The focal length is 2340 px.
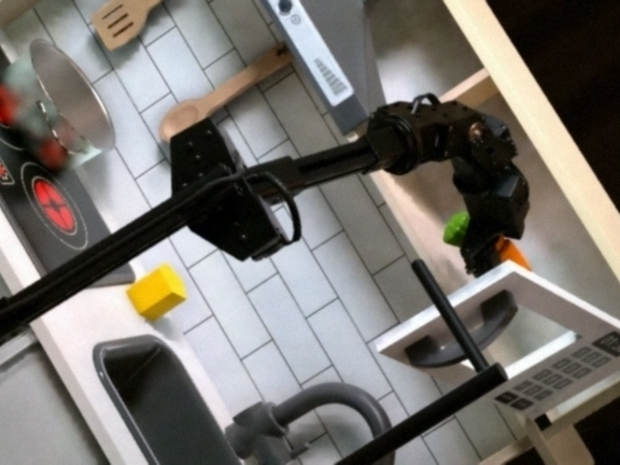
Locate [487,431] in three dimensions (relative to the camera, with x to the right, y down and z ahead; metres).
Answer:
(0.157, 0.176, 2.078)

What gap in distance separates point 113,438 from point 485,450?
363 mm

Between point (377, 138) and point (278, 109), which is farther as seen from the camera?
point (278, 109)

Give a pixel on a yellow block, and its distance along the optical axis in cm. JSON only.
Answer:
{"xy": [163, 284], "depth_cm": 209.0}

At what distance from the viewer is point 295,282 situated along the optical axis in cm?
213.2

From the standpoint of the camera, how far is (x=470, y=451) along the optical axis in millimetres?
2083

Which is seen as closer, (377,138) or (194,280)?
(377,138)

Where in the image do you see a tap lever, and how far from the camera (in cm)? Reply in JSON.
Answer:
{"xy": [285, 460], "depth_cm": 209.7}

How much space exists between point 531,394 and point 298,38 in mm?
369

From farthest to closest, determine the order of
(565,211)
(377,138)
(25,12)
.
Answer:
(25,12) > (565,211) > (377,138)

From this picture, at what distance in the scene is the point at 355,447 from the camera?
211.7 cm

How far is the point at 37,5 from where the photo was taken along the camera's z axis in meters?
2.203

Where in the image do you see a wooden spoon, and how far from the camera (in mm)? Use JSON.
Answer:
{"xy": [223, 93], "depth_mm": 2125}

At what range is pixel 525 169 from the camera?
6.786 ft

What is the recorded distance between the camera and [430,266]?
6.529 feet

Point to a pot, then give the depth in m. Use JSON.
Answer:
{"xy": [29, 95], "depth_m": 2.059}

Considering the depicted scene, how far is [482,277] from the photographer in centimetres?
171.1

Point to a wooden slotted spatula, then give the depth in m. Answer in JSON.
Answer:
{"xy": [141, 12], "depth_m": 2.148}

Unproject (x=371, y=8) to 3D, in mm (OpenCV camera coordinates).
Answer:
(56, -202, 2108)

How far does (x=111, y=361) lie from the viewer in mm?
2010

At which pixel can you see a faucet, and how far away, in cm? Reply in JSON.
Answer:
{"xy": [313, 399], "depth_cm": 208.7}

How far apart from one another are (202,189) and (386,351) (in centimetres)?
20.5

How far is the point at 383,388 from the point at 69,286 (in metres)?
0.516
